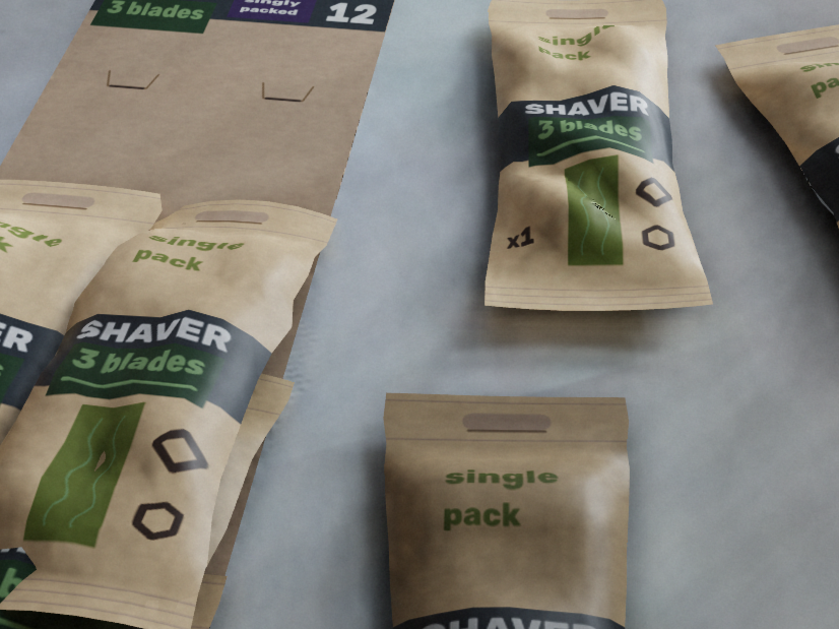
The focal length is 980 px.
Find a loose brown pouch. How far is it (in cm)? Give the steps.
Location: (534, 601)
Endpoints: (392, 608), (625, 608)
Apparent span = 625 - 392 = 233 px
Real span ≈ 5.5 cm
Depth = focal length · real span / apparent span = 980 · 5.5 / 233 = 23.1 cm
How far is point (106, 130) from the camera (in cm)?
33.5
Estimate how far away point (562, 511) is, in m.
0.236
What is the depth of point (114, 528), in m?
0.219
